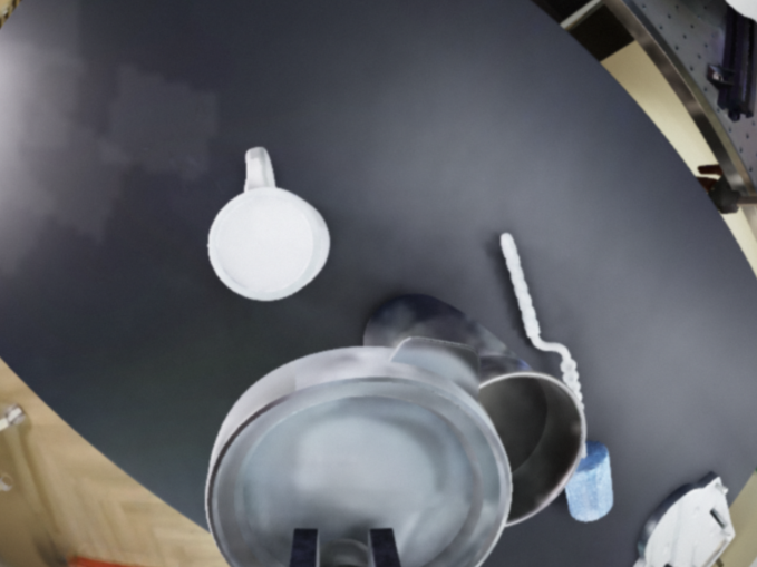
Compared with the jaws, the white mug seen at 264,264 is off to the left.
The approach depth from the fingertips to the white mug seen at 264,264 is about 6 in.
